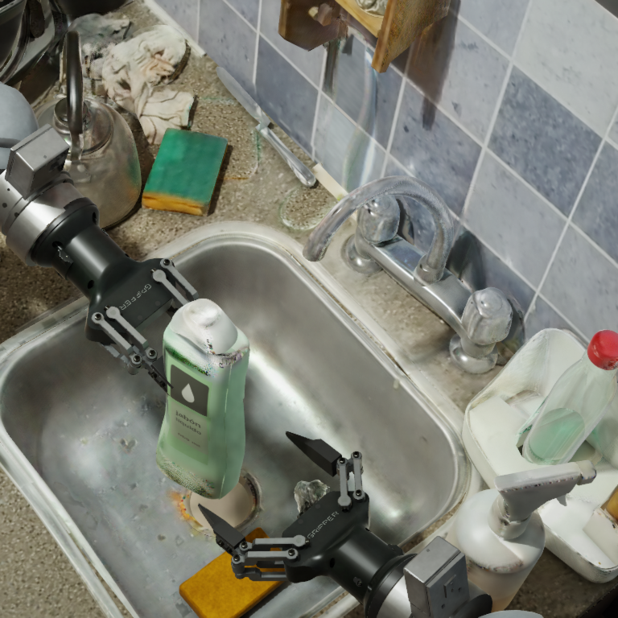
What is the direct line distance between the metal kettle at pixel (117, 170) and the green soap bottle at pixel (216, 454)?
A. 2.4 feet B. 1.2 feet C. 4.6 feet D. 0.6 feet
B
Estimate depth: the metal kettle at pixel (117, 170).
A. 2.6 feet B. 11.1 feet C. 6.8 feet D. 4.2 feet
D
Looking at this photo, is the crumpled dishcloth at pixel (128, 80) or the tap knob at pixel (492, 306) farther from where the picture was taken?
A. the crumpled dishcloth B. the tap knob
A
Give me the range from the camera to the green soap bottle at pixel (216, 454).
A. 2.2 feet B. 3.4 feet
B
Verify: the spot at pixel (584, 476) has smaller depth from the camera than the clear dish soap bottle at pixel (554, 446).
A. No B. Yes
B
